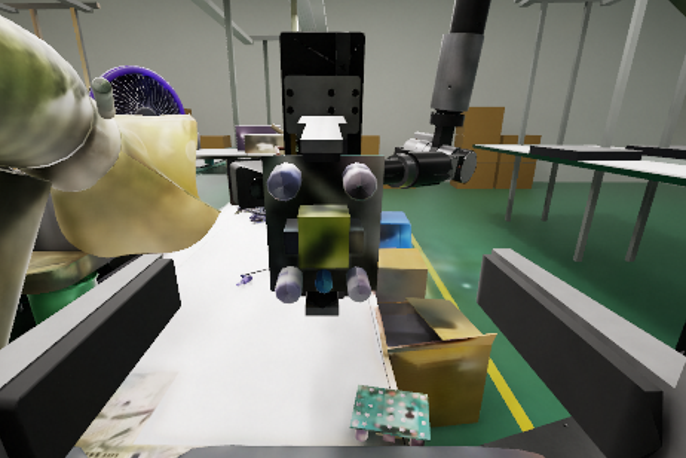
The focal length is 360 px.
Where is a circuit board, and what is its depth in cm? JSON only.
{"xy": [376, 412], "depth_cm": 25.3}
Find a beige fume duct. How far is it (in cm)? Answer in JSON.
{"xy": [61, 140], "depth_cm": 21.4}
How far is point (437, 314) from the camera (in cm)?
130.7
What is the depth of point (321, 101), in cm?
18.2
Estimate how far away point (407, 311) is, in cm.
142.2
